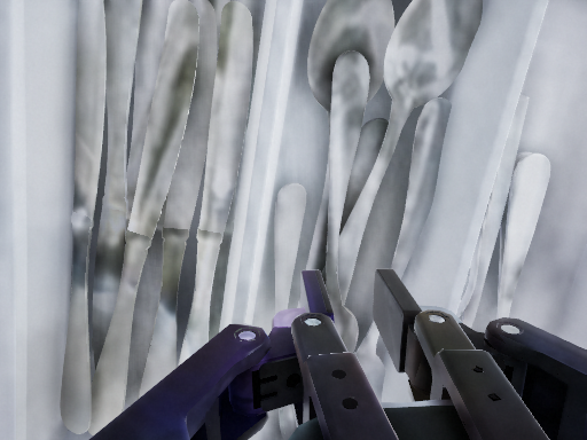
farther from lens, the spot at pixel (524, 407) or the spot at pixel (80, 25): spot at pixel (80, 25)
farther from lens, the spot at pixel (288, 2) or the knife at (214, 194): knife at (214, 194)
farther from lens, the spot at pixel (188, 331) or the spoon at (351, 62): spot at pixel (188, 331)
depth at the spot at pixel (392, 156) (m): 0.213
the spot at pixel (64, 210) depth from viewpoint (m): 0.202
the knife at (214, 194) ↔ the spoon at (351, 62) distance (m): 0.085
